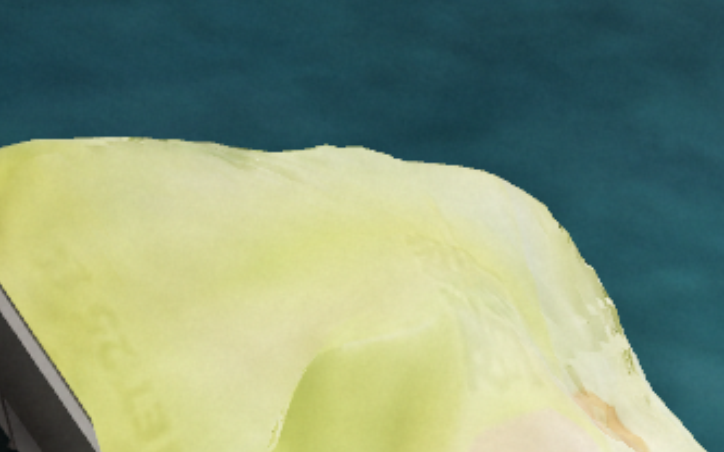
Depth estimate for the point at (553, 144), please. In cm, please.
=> About 39.8 cm
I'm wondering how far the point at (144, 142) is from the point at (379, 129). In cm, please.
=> About 9.3 cm
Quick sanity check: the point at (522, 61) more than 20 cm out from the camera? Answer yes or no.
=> Yes
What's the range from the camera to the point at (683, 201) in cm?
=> About 39.0 cm
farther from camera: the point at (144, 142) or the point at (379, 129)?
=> The point at (379, 129)
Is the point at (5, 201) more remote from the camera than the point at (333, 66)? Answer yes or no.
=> No
